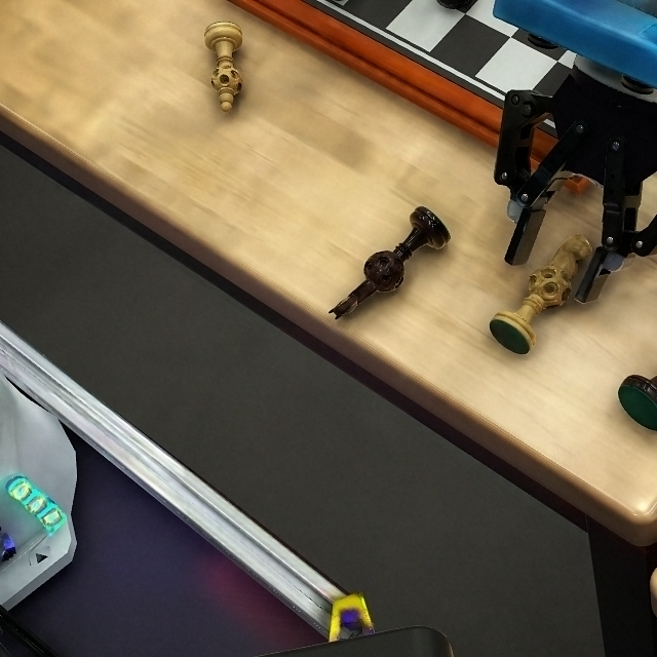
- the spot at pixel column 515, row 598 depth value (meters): 2.02
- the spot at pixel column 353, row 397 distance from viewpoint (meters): 2.20
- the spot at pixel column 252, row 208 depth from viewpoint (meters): 1.15
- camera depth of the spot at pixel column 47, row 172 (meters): 1.35
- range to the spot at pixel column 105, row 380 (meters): 2.29
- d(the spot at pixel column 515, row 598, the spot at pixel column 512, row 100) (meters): 1.08
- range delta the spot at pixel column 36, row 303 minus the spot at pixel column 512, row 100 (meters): 1.33
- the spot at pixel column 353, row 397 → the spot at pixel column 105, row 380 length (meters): 0.34
